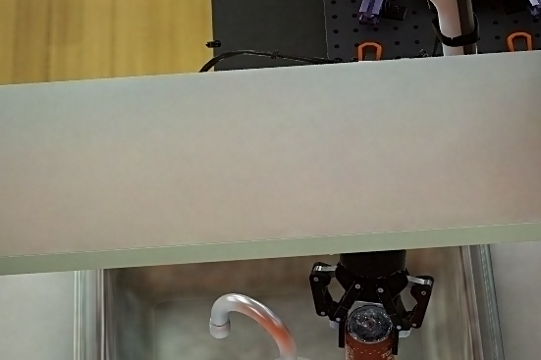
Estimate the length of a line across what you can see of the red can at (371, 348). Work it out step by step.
Physical size ≈ 5.3 cm
Opposite edges: (345, 348), (391, 348)
Size in pixels = 391 - 345 = 46 px
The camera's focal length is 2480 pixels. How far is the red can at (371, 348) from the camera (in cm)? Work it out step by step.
Depth = focal length × physical size / size in pixels = 2480 × 5.3 / 46 = 285.7 cm
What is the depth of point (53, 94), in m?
2.377
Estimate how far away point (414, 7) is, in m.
3.174
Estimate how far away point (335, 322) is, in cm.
284.1
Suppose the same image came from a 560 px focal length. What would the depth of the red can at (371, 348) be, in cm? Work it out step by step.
Depth = focal length × physical size / size in pixels = 560 × 5.3 / 46 = 64.5 cm
